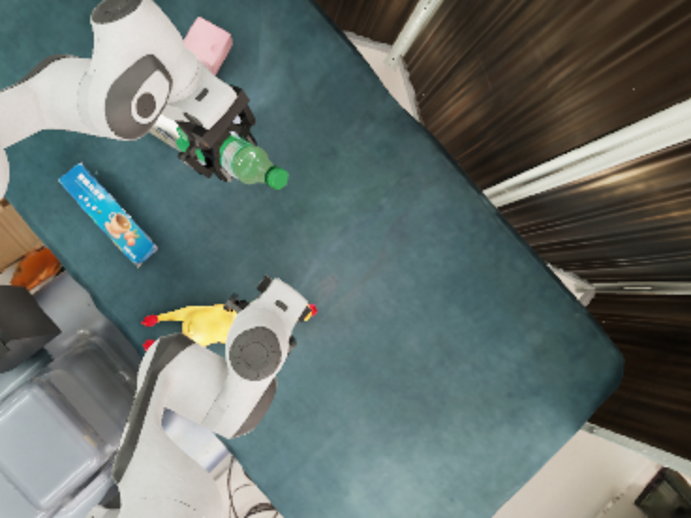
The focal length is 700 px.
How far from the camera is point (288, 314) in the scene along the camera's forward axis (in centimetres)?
106.8

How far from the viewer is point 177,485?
29.91 inches

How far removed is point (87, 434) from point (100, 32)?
2.514ft

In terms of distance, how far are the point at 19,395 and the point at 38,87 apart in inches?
25.06

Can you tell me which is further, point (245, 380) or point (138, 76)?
point (245, 380)

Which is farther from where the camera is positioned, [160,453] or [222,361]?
[222,361]

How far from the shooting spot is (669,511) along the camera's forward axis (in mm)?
2249

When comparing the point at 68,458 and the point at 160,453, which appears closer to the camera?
the point at 160,453

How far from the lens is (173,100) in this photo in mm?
944

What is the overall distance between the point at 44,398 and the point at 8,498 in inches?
9.47

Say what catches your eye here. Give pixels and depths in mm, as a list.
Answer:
- blue box (128, 246): 1293 mm
- green plastic bottle (239, 156): 1078 mm

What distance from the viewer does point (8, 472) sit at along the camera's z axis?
125.6 centimetres

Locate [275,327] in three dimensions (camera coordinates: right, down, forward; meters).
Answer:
(-0.097, 0.092, 0.951)

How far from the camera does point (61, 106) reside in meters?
0.876

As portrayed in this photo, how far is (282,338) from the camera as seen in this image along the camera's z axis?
0.948m

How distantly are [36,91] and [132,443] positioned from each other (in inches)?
17.82

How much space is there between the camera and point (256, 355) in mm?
924

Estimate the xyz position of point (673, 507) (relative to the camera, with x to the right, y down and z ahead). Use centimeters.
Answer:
(103.3, 78.6, 225.1)
